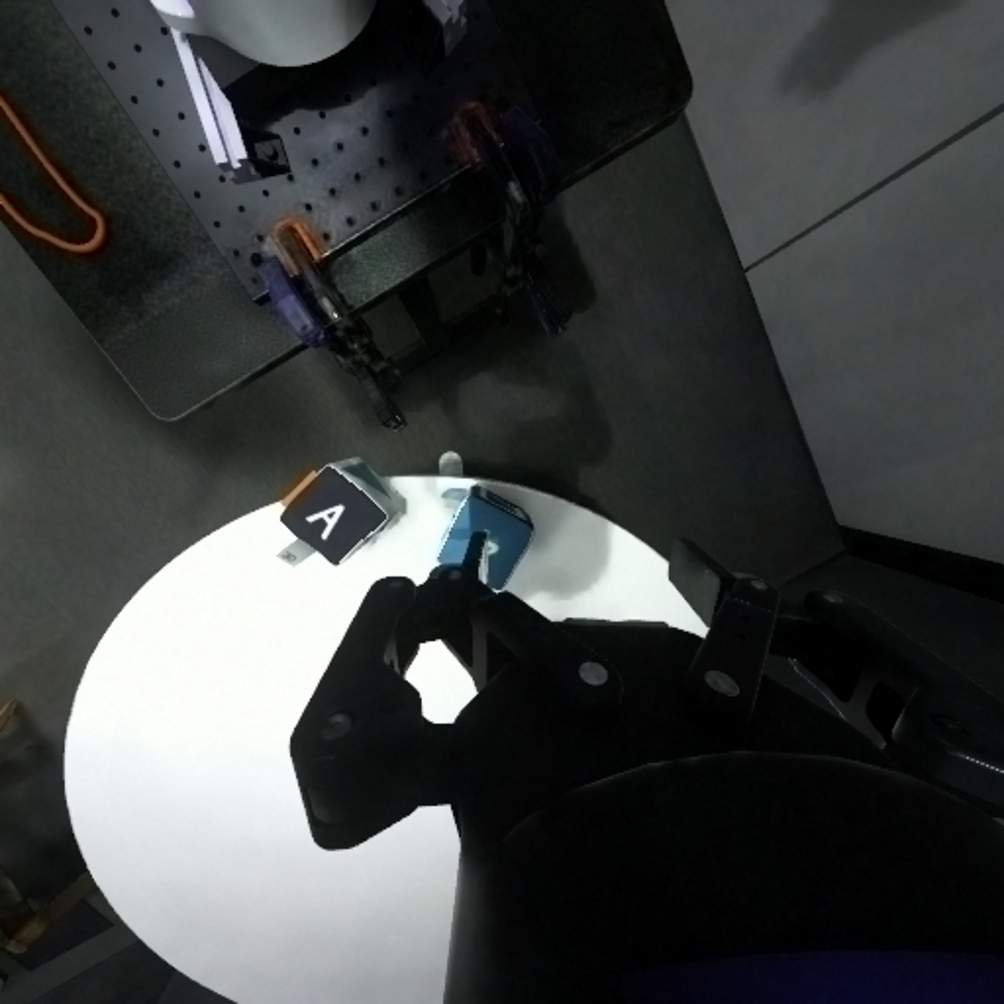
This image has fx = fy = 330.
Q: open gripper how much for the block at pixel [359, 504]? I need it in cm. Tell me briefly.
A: Width-wise, the block at pixel [359, 504] comes in at 8.4 cm.
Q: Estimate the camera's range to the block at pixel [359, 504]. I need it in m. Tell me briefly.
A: The camera sees the block at pixel [359, 504] at a depth of 0.319 m.
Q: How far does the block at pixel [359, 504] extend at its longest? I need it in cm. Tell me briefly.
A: A ruler laid along the block at pixel [359, 504] would read about 12.4 cm.
